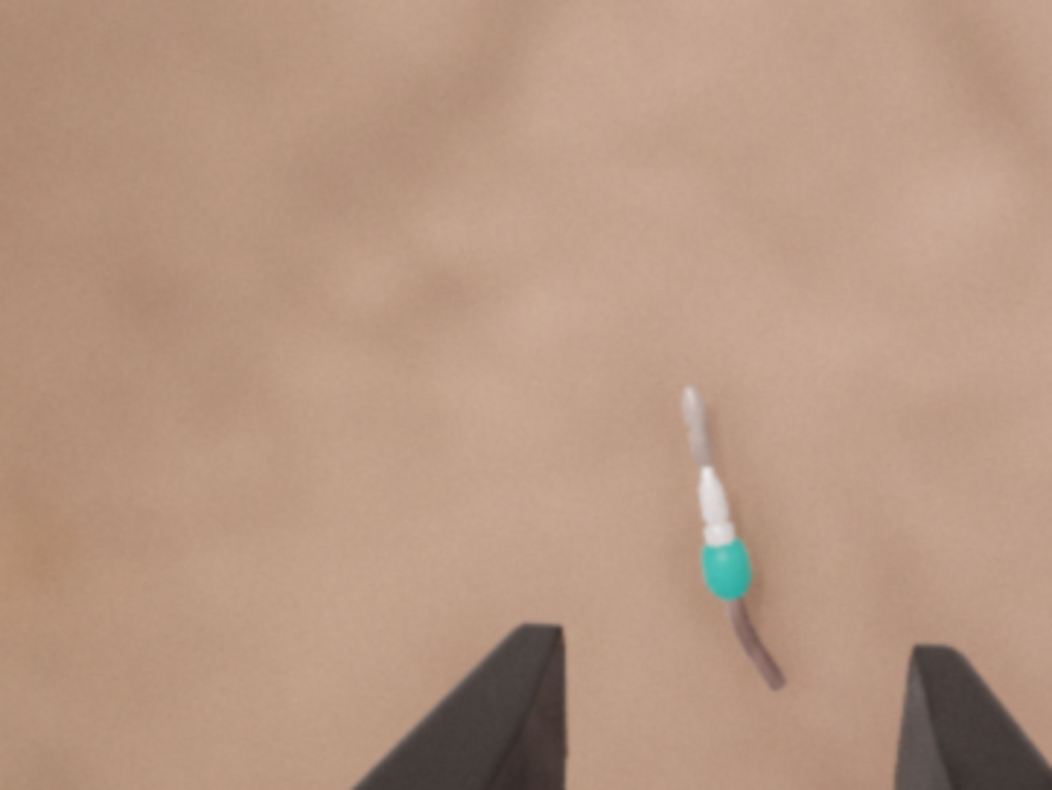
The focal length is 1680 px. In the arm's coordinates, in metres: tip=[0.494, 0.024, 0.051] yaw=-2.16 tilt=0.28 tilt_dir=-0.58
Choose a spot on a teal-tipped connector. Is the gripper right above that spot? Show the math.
Teal-tipped connector: pixel (718, 561)
Going straight down, the gripper lands at: (749, 494)
Gap right in the image ≈ -0.002 m
Gap up in the image ≈ -0.004 m
Image right, in the arm's axes = (cos(yaw), sin(yaw)) = (cos(-2.16), sin(-2.16)) = (-0.556, -0.831)
Image up, in the arm's axes = (-sin(yaw), cos(yaw)) = (0.831, -0.556)
Move = gap right × image right + gap up × image up = -0.002 × (-0.556, -0.831) + (-0.004) × (0.831, -0.556) = (-0.002, 0.004) m
Target = tip + move = (0.494, 0.024) + (-0.002, 0.004) = (0.492, 0.028) m
Distance to move = √((-0.002)² + 0.004²) = 0.004 m
Lined up (within 0.02 m)? 0.004 < 0.02, so yes
